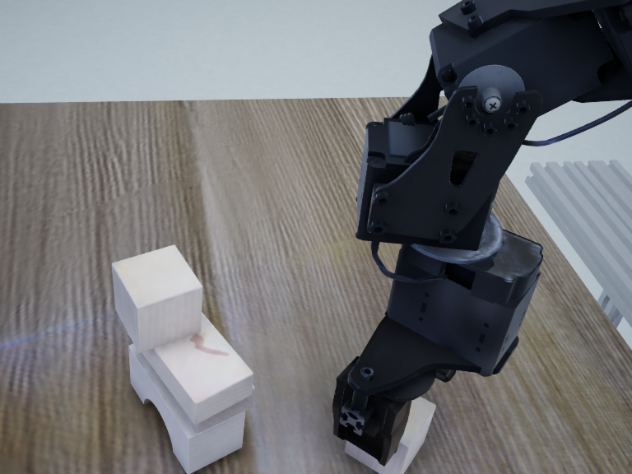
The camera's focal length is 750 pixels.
Operator: Depth check: is the spot at (530, 471) in front of the white block seen at (164, 305) from the camera's point of view? (yes/no)
Robot: no
Operator: I'd like the distance from the camera to the flat wooden block seen at (227, 379). A rough figure will do. Say it as you would aloud.
Robot: thirty-one centimetres
Operator: I need to know if the spot at (261, 281) is closer than 70 centimetres to the camera. (yes/no)
Robot: yes
Operator: Report the depth value at the wooden arch block seen at (142, 376). A rough figure will do. Say it as you would aloud.
Robot: thirty-five centimetres
Operator: Give me the range from the camera to the spot at (34, 443). A rough figure will do. Say it as you would aloud.
Robot: thirty-five centimetres
Operator: Which one is closer to the lens, the spot at (364, 382) or the spot at (600, 336), in this image?
Robot: the spot at (364, 382)
